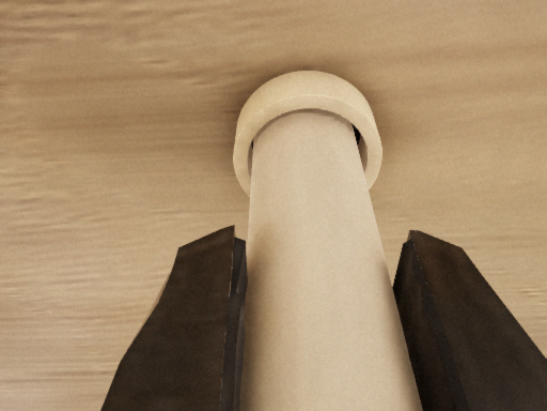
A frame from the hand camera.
**distance camera the spot at column 369, row 214
Reply in plain English.**
Roughly 0.099 m.

**distance camera the spot at column 334, row 240
Reply in plain English.**
Roughly 0.086 m.

**distance camera the spot at column 155, row 146
Reply in plain English.**
Roughly 0.146 m.

**distance camera the spot at column 259, row 172
Reply in plain English.**
Roughly 0.113 m.

**distance camera the spot at column 388, row 324
Reply in plain English.**
Roughly 0.075 m.

